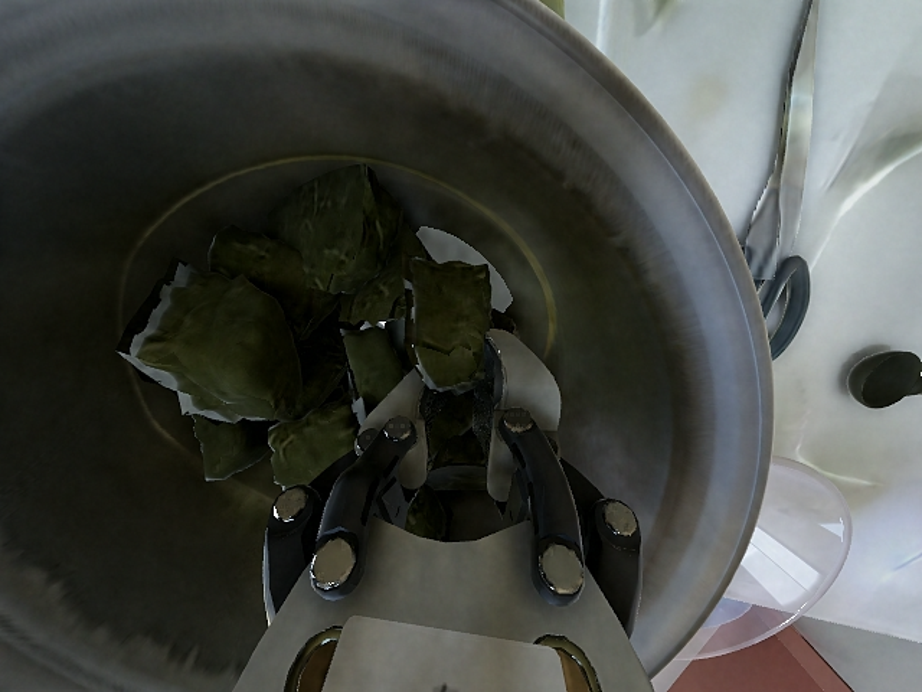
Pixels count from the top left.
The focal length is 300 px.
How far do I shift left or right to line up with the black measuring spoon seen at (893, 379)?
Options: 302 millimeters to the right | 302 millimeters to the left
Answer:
302 millimeters to the right
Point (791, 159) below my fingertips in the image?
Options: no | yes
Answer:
no
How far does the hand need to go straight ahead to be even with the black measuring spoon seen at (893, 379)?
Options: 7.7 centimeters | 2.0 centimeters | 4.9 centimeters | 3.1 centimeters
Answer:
4.9 centimeters
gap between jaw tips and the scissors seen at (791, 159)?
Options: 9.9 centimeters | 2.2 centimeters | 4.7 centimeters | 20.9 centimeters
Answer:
20.9 centimeters
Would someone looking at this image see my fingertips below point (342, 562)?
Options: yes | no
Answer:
no
